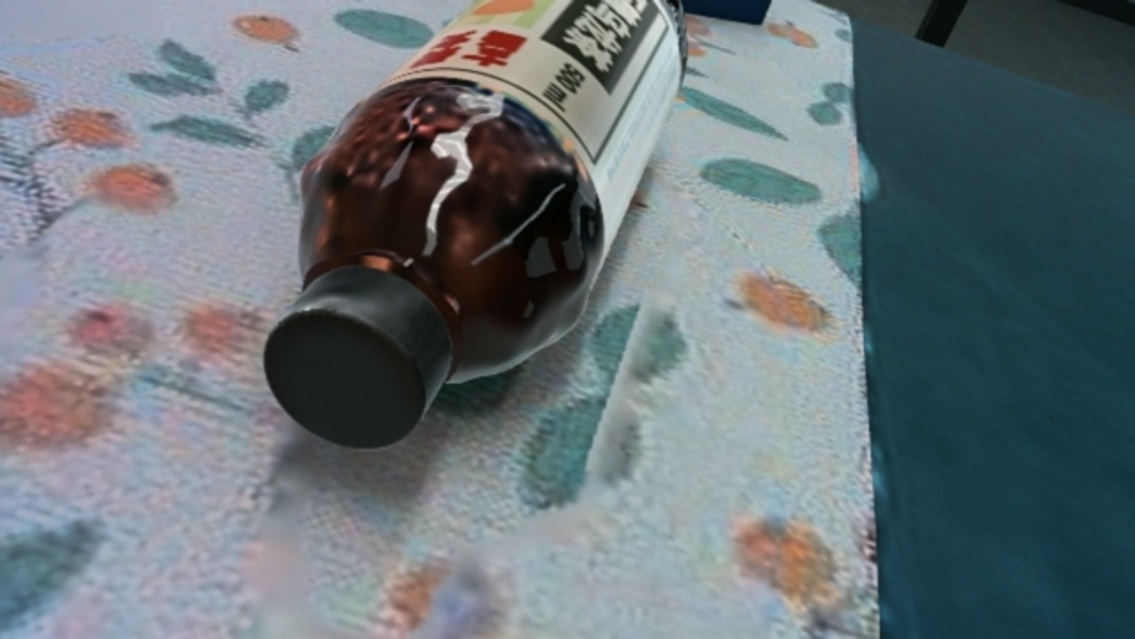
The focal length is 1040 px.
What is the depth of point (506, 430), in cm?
22.6
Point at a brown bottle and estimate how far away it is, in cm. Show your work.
Pixel: (534, 94)
Edge pixels: (358, 104), (622, 219)
Size in the image = √((622 - 358)² + (219 - 104)²) = 288 px
True size ≈ 6.1 cm
Depth = focal length · true size / size in the image = 1040 · 6.1 / 288 = 22.0 cm
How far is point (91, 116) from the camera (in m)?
0.279
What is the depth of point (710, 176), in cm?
35.3
